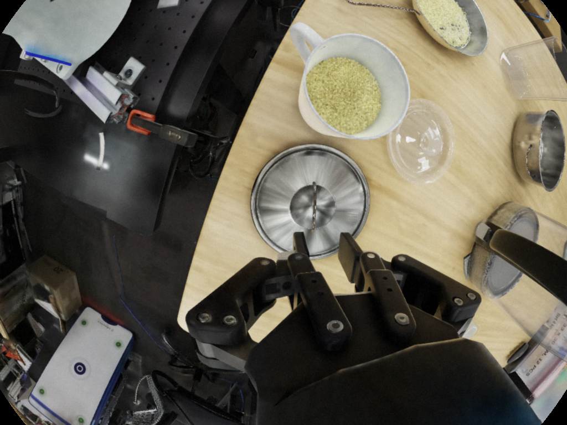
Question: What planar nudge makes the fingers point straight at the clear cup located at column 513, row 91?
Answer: Right by 0.297 m, up by 0.185 m.

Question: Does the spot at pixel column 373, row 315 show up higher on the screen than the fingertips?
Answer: No.

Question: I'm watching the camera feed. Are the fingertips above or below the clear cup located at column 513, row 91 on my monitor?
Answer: Below.

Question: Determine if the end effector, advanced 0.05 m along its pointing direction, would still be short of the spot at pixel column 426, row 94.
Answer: Yes.

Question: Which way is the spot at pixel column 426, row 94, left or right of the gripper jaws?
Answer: Right.

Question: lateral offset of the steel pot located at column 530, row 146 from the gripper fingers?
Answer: Right by 0.294 m.

